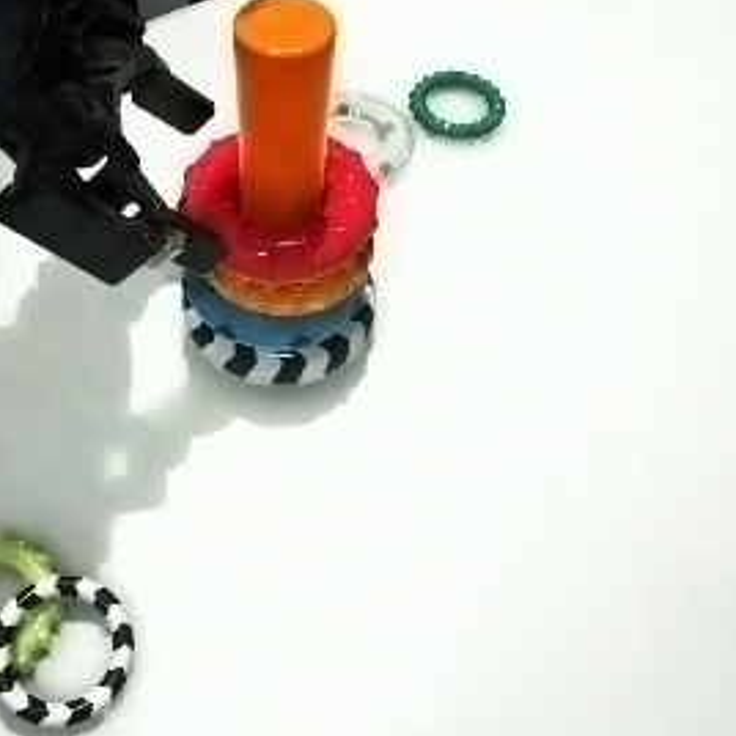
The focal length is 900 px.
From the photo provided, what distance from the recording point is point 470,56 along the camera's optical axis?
2.069ft

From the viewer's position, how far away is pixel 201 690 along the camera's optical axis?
38.8 centimetres

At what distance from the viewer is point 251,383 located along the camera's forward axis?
470 millimetres

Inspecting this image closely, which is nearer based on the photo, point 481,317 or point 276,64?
point 276,64

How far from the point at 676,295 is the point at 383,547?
23.2 centimetres

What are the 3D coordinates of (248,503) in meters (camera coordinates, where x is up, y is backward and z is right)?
(-0.065, -0.434, -0.058)

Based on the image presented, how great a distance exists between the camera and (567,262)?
1.755 feet

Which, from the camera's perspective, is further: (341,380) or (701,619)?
(341,380)

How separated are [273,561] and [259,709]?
0.210ft

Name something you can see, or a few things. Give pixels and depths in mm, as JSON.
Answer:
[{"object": "green ring", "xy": [432, 119], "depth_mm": 576}, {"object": "orange stand", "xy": [292, 127], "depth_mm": 355}]

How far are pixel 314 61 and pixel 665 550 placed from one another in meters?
0.28

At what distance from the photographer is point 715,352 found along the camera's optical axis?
1.671 feet

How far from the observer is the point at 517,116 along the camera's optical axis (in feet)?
1.97

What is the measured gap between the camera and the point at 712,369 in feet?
1.65

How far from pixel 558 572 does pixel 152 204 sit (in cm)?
24.9

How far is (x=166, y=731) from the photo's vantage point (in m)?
0.38

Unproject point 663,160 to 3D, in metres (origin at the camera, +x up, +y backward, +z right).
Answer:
(0.134, -0.588, 0.187)

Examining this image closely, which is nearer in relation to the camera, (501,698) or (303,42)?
(303,42)
